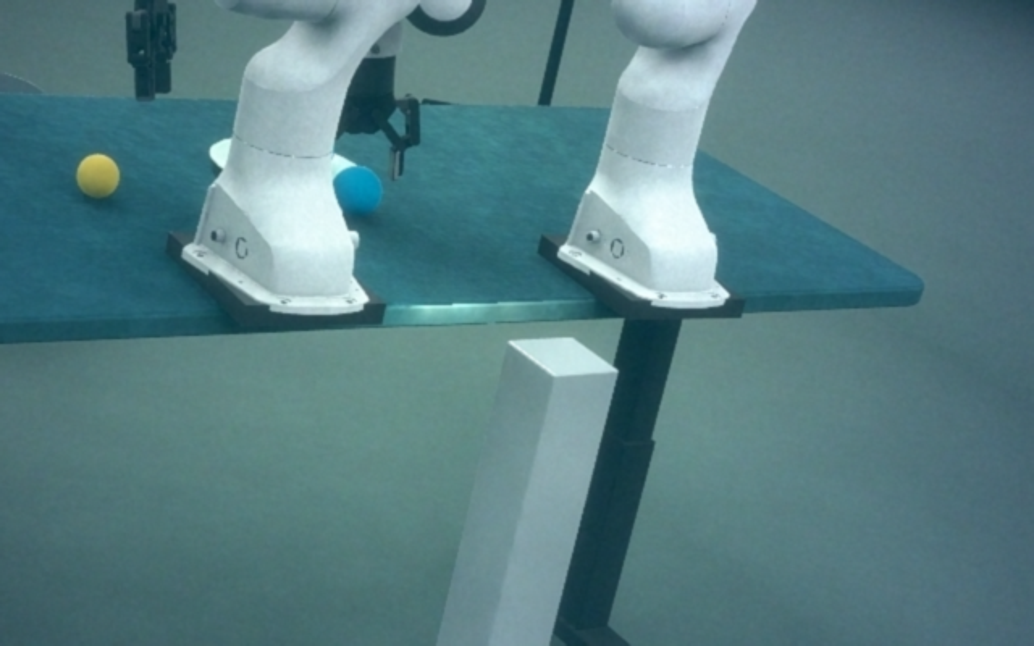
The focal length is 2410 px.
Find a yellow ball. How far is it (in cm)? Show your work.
Pixel: (99, 178)
Edges: (98, 155), (98, 198)
Size in pixels = 198 − 155 = 43 px
True size ≈ 5.0 cm
Distance = focal length × true size / size in pixels = 2410 × 5.0 / 43 = 280.2 cm
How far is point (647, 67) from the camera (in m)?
2.867
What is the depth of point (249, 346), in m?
4.381
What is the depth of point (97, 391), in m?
4.055
